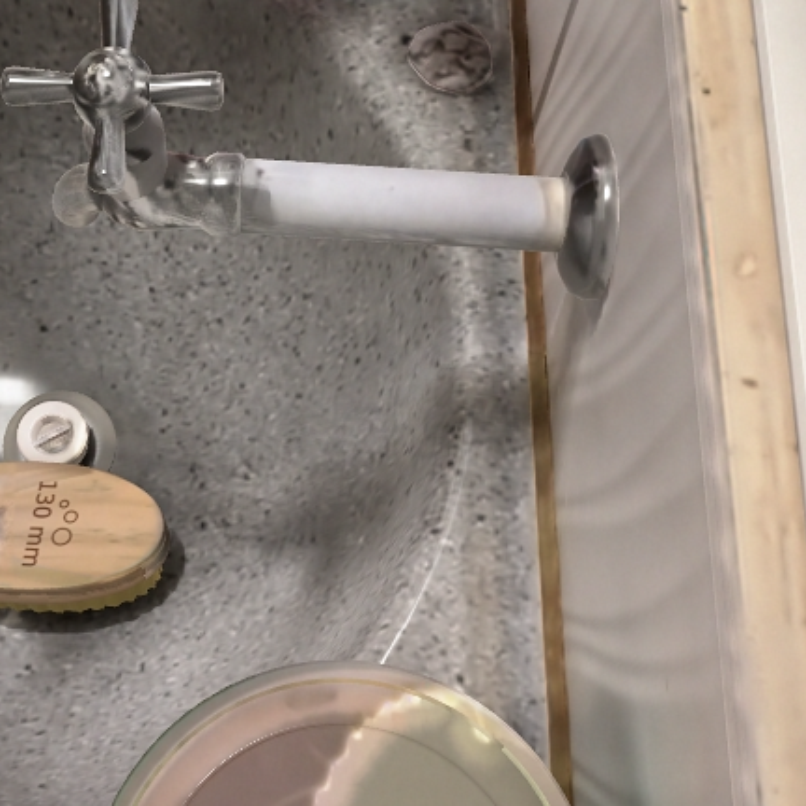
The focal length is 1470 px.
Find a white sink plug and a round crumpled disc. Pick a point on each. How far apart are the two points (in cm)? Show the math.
White sink plug: at (51, 422), depth ≈ 74.3 cm
Round crumpled disc: at (465, 62), depth ≈ 60.5 cm
Gap in the image plane ≈ 24.3 cm
Depth gap = 74.3 - 60.5 = 13.8 cm
Distance = sqrt(gap in the image plane^2 + depth gap^2) = sqrt(24.3^2 + 13.8^2) = 27.9 cm
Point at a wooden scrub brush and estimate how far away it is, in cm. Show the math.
Pixel: (94, 532)
Edge pixels: (27, 461), (27, 610)
Size in pixels = 610 - 461 = 149 px
True size ≈ 7.2 cm
Depth = focal length * true size / size in pixels = 1470 * 7.2 / 149 = 71.0 cm
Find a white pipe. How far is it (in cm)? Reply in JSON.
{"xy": [278, 196], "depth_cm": 45.6}
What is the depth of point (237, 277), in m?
0.734
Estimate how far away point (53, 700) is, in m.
0.693
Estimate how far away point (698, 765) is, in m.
0.358
